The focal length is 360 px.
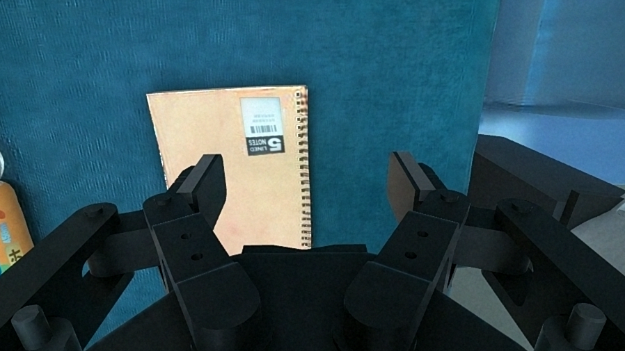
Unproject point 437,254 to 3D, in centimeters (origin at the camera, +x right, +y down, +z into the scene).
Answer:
(2.6, 1.7, 7.7)

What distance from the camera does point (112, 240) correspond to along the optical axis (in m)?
0.102

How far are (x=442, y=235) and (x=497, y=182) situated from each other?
49.4 centimetres

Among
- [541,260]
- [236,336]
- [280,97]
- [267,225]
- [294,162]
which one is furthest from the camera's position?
[267,225]

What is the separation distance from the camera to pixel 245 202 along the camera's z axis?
15.07 inches

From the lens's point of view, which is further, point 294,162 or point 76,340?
point 294,162

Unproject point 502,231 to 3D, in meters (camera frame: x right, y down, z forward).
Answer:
(0.053, 0.015, 0.103)

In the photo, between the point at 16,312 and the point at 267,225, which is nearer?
the point at 16,312

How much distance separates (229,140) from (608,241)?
388mm

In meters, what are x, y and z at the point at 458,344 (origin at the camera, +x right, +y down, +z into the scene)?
(0.025, 0.029, 0.064)

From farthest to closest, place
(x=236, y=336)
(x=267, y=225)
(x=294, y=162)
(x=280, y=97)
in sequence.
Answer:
(x=267, y=225) > (x=294, y=162) > (x=280, y=97) > (x=236, y=336)

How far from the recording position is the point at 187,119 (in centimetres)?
34.6

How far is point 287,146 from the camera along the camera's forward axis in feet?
1.191

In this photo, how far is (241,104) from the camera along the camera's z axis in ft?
1.125

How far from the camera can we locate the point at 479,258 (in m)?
0.108

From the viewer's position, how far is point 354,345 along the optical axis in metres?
0.061

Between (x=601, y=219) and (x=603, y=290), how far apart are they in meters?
0.397

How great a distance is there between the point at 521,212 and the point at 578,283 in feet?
0.093

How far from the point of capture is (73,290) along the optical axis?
8.5 cm

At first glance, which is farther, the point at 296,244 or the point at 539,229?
the point at 296,244

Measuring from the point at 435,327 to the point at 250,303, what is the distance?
0.112 feet

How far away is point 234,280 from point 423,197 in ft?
0.238

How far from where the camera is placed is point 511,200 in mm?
108
